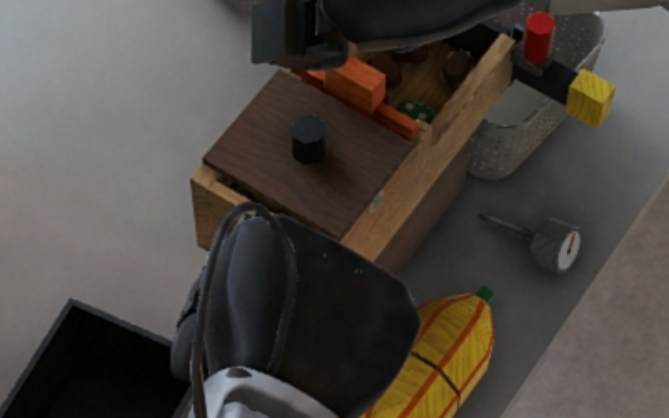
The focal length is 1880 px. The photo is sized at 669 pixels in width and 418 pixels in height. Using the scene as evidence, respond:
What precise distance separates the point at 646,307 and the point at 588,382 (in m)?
0.105

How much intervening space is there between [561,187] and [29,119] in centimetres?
30.7

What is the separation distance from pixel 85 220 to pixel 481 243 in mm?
220

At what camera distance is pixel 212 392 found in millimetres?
703

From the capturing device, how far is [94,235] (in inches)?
41.17

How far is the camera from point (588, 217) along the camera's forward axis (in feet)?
3.458

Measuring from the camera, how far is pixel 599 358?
1.841 meters

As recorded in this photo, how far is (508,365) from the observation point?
1.005 m

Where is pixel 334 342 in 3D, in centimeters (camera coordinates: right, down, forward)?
(0.0, 5.2, 73.5)

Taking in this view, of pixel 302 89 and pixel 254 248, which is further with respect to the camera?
pixel 302 89

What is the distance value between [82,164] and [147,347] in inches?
5.99

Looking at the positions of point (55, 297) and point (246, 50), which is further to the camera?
point (246, 50)

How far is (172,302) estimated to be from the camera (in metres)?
1.024

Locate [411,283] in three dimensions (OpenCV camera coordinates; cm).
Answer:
(4.2, 4.1, 103.1)

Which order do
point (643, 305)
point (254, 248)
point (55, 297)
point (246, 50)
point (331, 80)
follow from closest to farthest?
point (254, 248) → point (331, 80) → point (55, 297) → point (246, 50) → point (643, 305)

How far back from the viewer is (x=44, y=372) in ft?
3.147

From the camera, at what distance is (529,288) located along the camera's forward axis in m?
1.030

